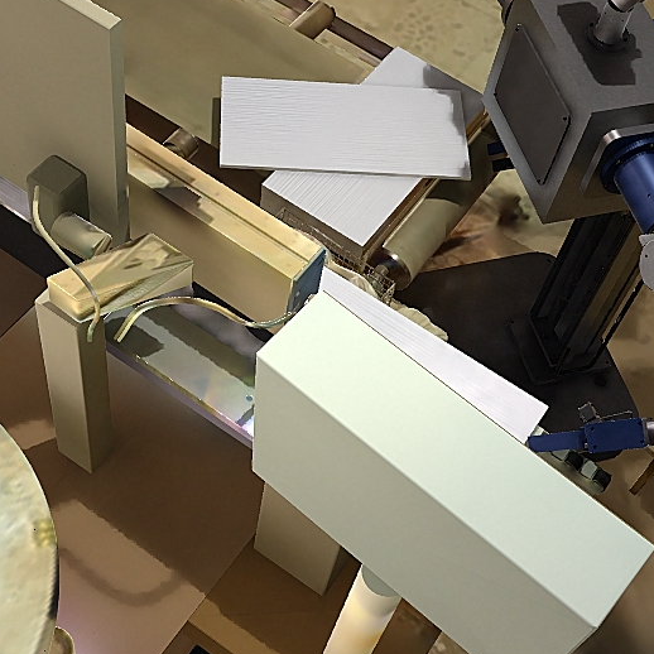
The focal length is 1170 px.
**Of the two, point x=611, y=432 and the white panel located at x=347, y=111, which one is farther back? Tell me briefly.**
The white panel located at x=347, y=111, by depth.

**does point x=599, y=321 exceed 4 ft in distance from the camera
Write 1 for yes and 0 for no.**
1

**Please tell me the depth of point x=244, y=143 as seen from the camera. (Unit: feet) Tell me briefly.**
Around 7.6 ft.

